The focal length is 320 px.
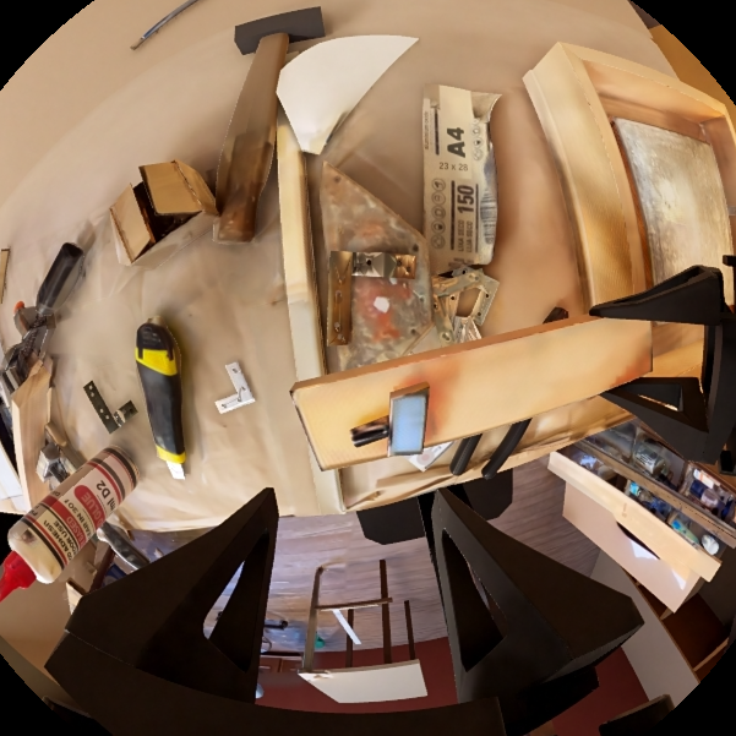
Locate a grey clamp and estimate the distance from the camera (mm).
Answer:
[53,469], 261 mm

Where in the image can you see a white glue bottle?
(90, 486)

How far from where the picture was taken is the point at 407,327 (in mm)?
212

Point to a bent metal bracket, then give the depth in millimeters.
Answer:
[336,306], 204 millimeters

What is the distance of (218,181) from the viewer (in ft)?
0.658

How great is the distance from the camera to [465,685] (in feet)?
0.176

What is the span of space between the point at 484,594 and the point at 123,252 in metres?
0.812

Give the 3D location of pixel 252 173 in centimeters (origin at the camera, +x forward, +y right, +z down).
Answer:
(19.9, -8.7, -14.9)

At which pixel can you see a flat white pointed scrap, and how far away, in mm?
(334, 69), 183 mm

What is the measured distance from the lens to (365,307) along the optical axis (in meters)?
0.210

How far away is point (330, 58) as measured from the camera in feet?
0.585

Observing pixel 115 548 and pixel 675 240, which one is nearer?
pixel 675 240

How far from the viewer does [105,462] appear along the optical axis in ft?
0.817

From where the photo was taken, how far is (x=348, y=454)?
0.508 feet

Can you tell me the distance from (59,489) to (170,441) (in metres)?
0.138

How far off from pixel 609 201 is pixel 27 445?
66.6 cm

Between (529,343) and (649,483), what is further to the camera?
(649,483)

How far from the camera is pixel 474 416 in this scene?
149mm

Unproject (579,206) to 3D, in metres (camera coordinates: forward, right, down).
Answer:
(0.205, 0.183, -0.139)

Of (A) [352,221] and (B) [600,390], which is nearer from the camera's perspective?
(B) [600,390]

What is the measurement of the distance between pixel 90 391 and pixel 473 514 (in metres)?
0.385

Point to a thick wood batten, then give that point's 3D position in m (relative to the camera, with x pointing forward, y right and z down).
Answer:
(327,403), at (0.147, -0.019, 0.017)
